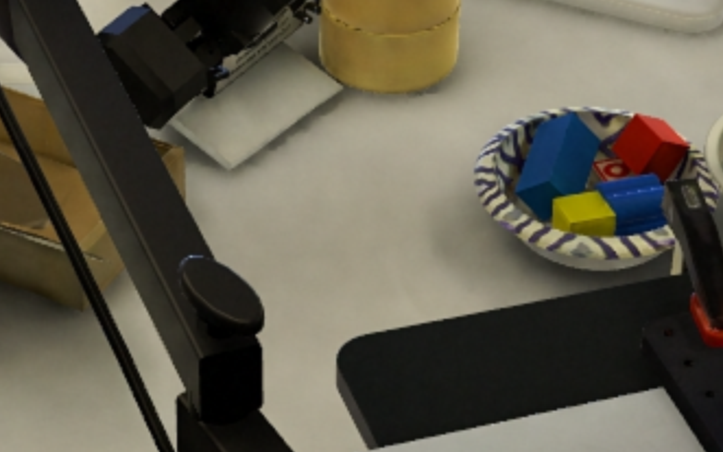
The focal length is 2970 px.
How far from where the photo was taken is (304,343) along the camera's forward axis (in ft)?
5.753

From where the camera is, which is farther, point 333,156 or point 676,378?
point 333,156

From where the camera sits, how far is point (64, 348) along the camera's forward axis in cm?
174.4

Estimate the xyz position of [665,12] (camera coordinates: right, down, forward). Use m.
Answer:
(0.207, -0.146, 2.025)

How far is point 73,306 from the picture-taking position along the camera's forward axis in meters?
1.771

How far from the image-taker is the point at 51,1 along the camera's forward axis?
1.025 m

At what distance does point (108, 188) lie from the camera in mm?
949

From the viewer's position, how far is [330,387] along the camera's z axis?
5.653 ft

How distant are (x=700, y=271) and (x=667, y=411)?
0.277ft

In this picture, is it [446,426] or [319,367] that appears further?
[319,367]

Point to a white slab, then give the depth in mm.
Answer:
(258, 114), 1915 mm

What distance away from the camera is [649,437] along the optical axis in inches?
57.82

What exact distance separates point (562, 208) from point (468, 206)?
0.254ft

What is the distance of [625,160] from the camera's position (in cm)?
184.7

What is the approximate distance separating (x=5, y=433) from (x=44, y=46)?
0.708 m

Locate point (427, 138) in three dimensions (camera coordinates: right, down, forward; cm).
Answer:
(4.2, -5.7, 192.1)

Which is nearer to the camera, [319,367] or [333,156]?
[319,367]

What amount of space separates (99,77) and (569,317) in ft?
1.966
